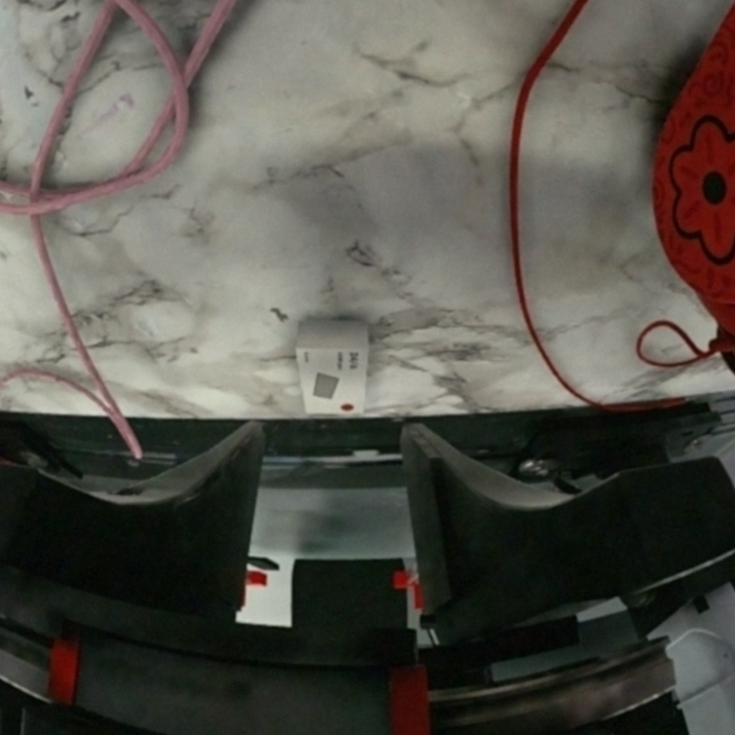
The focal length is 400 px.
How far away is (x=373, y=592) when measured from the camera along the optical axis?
138.8 cm

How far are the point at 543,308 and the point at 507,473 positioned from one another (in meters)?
0.209

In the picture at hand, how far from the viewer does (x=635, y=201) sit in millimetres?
122

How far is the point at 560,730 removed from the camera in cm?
2.2

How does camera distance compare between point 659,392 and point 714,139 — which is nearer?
point 714,139

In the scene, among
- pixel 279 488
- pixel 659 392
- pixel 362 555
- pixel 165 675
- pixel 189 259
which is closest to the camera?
pixel 165 675

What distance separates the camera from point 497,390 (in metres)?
0.227

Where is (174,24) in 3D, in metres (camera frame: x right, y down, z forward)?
(-0.051, -0.094, 0.071)

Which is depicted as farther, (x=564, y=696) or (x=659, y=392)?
(x=659, y=392)

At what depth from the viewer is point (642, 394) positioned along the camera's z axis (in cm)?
24.4

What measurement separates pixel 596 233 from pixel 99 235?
0.198 meters

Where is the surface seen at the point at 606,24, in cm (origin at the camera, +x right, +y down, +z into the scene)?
(7.3, -9.9, 7.1)

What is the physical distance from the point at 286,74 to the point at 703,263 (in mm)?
127

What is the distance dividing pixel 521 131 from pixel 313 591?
1629mm

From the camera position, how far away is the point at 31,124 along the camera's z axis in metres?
0.083

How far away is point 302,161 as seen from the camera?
0.113 meters

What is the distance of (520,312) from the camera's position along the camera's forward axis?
17.3cm
